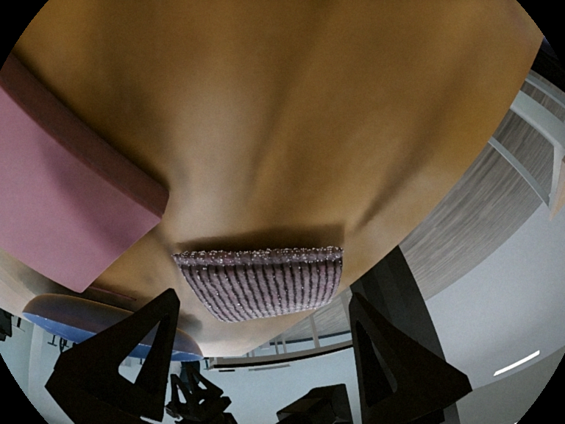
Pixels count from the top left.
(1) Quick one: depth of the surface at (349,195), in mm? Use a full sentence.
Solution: The surface at (349,195) is at a depth of 97 mm.
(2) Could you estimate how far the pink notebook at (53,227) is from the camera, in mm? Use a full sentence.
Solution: In this image, the depth of the pink notebook at (53,227) is roughly 60 mm.
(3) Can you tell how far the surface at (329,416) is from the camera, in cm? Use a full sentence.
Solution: The surface at (329,416) is at a depth of 32.5 cm.
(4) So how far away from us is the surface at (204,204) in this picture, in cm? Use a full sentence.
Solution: The surface at (204,204) sits 8.6 cm from the camera.
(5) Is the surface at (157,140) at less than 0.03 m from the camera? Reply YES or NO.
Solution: NO
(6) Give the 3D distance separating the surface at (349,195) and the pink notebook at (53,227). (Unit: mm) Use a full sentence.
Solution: Measured point to point, the surface at (349,195) and the pink notebook at (53,227) are 141 mm apart.
